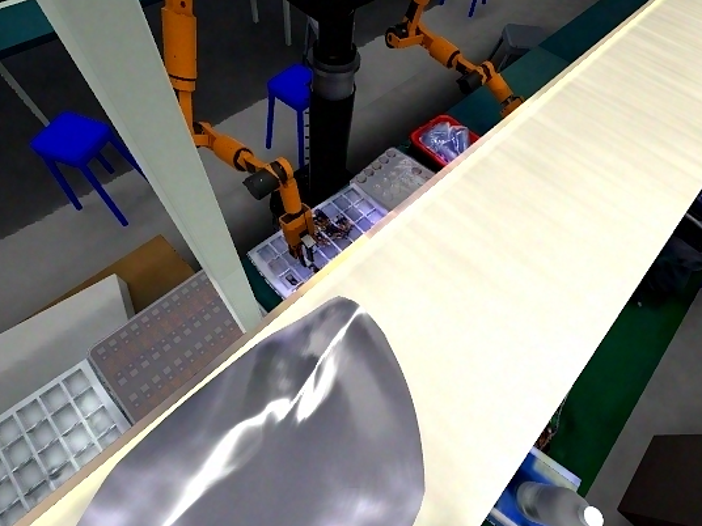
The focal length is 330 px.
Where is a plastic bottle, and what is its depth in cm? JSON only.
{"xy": [571, 518], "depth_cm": 57.7}
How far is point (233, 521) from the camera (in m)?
0.394
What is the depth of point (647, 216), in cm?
67.5
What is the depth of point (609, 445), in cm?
87.9
